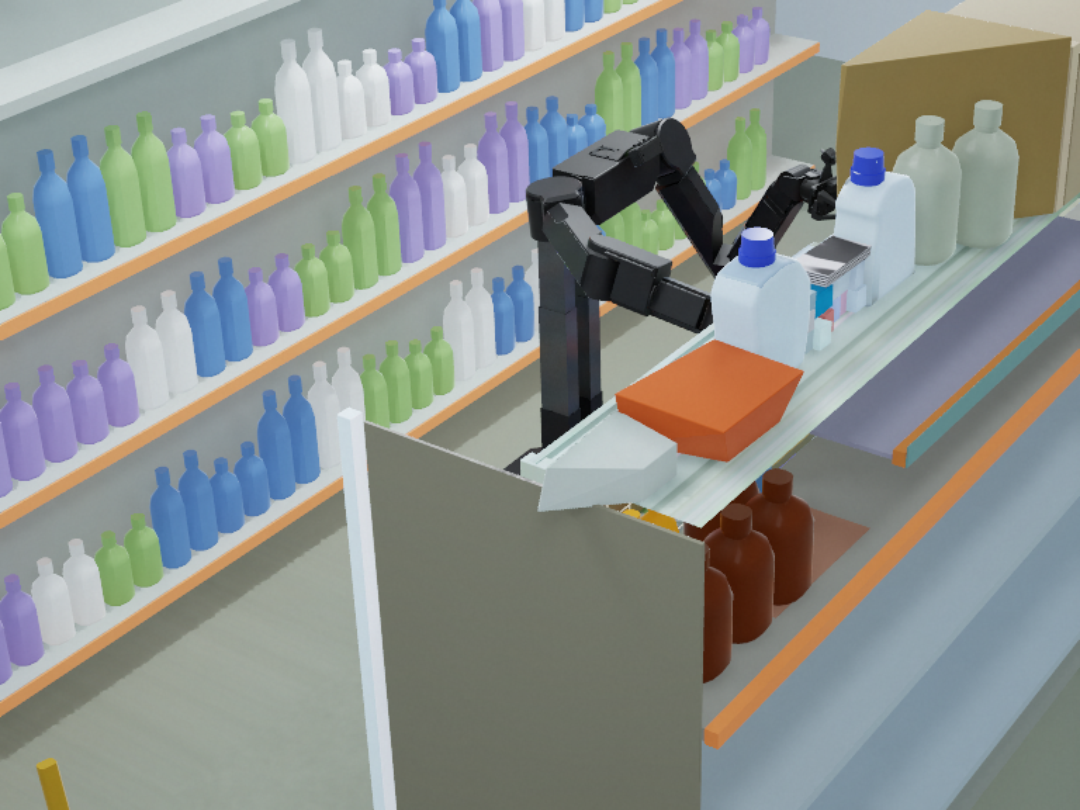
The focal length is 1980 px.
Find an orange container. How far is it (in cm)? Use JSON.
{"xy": [693, 408], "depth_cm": 300.7}
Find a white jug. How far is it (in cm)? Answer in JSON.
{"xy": [755, 277], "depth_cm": 313.1}
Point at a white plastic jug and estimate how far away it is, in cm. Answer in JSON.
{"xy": [879, 215], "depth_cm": 340.5}
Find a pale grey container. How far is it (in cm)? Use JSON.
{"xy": [605, 452], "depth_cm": 296.1}
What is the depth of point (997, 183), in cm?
361.6
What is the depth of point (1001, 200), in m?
3.639
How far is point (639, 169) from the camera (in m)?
4.329
